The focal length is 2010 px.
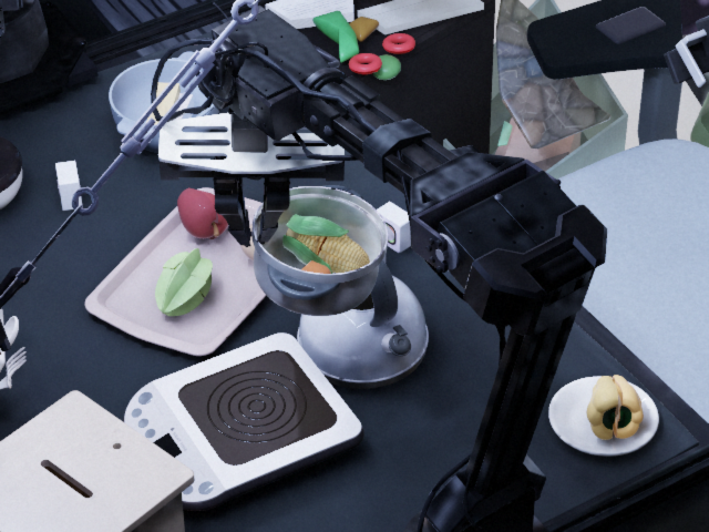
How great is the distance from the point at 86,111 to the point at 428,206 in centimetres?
92.9

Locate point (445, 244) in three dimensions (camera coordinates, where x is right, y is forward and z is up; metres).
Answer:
(0.060, 1.311, 0.014)

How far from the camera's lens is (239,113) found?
1572 millimetres

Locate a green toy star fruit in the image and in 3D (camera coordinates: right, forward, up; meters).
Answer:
(183,292), at (-0.164, 1.927, -0.025)

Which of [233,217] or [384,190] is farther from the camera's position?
[384,190]

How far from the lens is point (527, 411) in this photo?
1.425 m

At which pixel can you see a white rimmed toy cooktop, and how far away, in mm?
(205, 420), 1793 mm

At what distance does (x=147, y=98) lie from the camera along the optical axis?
7.167ft

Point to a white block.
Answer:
(65, 192)

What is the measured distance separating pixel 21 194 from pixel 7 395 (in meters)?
0.294

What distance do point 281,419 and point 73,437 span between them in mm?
206

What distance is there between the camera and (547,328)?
4.378ft

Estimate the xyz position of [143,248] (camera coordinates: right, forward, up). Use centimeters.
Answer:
(-21.1, 200.4, 1.7)

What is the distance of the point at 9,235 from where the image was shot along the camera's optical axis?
2.038m

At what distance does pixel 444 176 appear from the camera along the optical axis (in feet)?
4.470

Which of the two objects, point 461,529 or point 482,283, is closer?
point 482,283

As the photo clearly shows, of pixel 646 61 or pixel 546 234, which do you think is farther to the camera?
pixel 646 61

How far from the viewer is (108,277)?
196.9cm

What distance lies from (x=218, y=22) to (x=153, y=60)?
16.9 centimetres

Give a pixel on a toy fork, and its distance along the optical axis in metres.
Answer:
(7,379), 1.767 metres

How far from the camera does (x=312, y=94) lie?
1.441 metres
